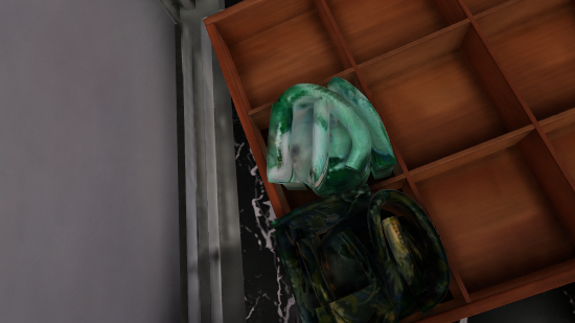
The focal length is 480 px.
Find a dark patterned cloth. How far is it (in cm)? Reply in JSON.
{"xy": [361, 247], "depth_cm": 29.5}
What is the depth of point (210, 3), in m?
0.481
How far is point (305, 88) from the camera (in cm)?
32.6
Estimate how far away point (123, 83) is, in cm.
37.1
